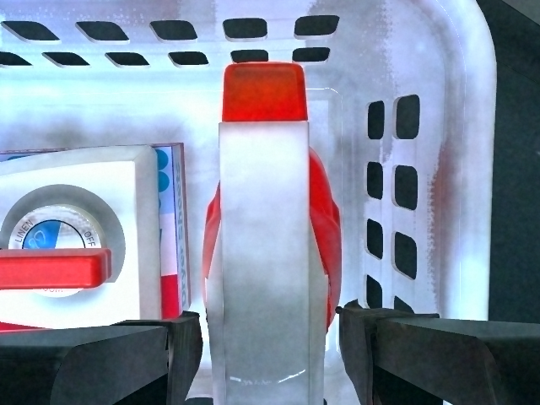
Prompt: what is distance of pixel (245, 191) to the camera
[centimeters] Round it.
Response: 10

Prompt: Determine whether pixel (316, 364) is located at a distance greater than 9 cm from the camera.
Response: yes

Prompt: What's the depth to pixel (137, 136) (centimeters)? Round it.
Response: 28

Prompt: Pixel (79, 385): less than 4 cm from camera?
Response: no

